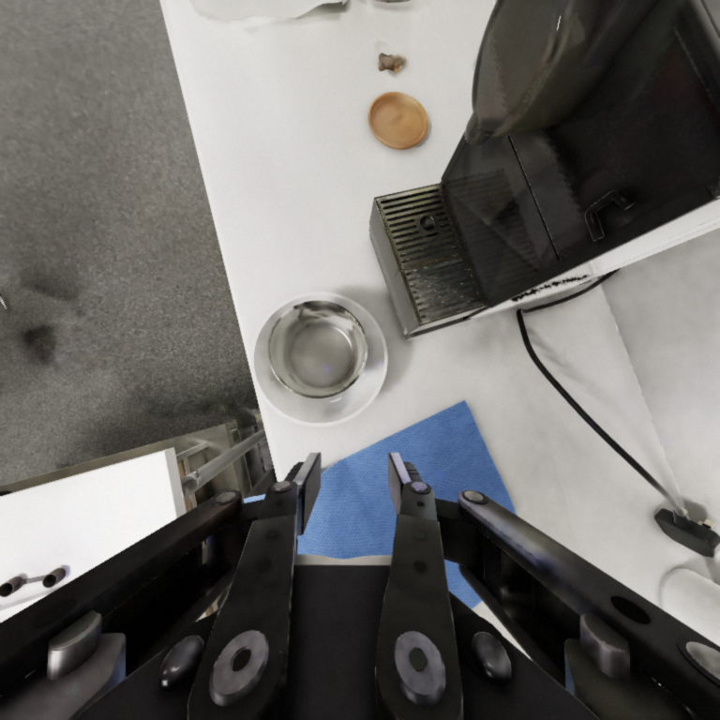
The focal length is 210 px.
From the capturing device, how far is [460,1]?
39.4cm

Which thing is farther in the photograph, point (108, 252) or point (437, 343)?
point (108, 252)

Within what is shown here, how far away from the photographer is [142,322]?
3.671 feet

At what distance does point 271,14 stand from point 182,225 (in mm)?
1204

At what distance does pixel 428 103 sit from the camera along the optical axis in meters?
0.36

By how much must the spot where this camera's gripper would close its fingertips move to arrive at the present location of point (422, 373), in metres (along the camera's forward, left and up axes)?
(0.184, -0.095, 0.046)

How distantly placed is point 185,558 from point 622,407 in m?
0.55

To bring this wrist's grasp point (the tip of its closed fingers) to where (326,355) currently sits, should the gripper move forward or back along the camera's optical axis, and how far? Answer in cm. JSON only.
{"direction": "forward", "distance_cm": 15.9}

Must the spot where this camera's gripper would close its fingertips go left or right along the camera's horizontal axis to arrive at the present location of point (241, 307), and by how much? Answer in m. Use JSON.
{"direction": "left", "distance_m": 0.162}

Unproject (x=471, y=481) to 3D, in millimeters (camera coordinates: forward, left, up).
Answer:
(300, -156, -170)

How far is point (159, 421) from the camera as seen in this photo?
1.08 m

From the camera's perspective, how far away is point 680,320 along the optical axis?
0.29m

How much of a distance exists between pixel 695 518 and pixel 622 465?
0.13 meters

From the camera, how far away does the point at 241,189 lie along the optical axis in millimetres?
316

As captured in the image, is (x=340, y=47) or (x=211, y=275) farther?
(x=211, y=275)

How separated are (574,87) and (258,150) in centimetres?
38.0

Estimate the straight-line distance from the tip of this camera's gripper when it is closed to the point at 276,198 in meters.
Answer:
0.38

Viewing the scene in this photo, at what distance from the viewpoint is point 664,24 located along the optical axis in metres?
0.10

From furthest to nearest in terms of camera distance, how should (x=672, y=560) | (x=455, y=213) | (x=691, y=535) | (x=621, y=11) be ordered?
1. (x=672, y=560)
2. (x=691, y=535)
3. (x=455, y=213)
4. (x=621, y=11)

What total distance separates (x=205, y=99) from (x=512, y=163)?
17.84 inches

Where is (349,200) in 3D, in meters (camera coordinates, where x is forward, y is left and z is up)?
(0.332, 0.017, 0.248)

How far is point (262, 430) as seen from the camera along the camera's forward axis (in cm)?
91.5

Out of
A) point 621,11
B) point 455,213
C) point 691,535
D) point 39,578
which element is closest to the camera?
point 621,11

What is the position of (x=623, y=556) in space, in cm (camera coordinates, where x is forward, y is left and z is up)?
(31.7, -39.0, -29.0)

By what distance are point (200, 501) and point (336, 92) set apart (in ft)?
3.62

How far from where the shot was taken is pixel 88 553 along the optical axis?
0.38 meters

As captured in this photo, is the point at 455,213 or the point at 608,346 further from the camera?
the point at 608,346
